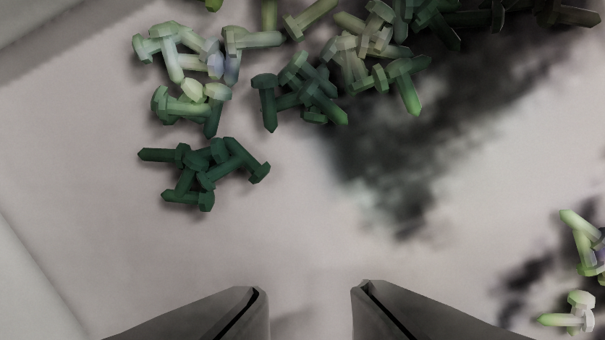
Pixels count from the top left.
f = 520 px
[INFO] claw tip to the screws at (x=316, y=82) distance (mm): 39
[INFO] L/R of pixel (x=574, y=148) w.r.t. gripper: right
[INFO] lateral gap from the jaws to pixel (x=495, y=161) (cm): right: 3.1
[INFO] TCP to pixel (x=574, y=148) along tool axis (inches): 0.7
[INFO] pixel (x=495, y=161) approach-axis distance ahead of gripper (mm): 19
